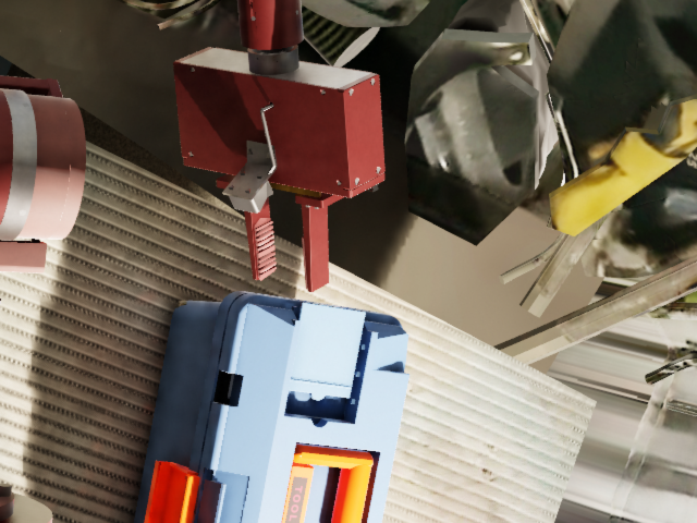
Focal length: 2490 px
From the viewpoint of this photo, the dark grey scrap at (468, 177) is 2.4 meters away.
Relative to the camera, the spot at pixel (230, 421) sits at a depth of 1.9 meters.
The scene depth at the spot at pixel (442, 344) is 2.2 meters.
Between the spot at pixel (142, 307) and the dark grey scrap at (468, 177), the distance is 0.5 meters.
From the lens, the spot at pixel (432, 392) is about 2.2 meters away.
Between the spot at pixel (230, 421) and the spot at pixel (432, 392), the distance is 0.3 meters.
The distance from the spot at pixel (194, 336) to the spot at pixel (442, 344) is 0.3 meters.
The nearer to the camera, of the spot at pixel (664, 211) and the spot at pixel (142, 307), is the spot at pixel (142, 307).
